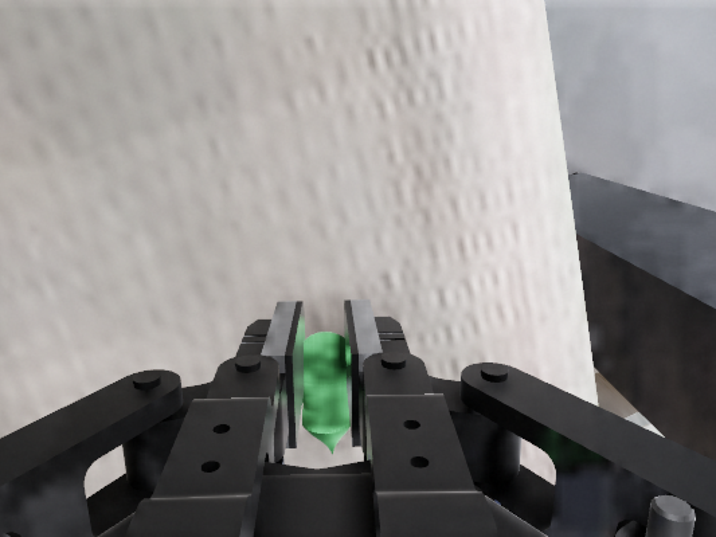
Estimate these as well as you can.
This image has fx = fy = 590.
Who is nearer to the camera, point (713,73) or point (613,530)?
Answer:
Point (613,530).
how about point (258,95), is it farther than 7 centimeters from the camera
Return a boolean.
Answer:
True
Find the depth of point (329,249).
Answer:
Around 16.9 centimeters.
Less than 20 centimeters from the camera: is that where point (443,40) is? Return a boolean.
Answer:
True
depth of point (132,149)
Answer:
Around 15.8 centimeters.
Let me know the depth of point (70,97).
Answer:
Around 15.3 centimeters.
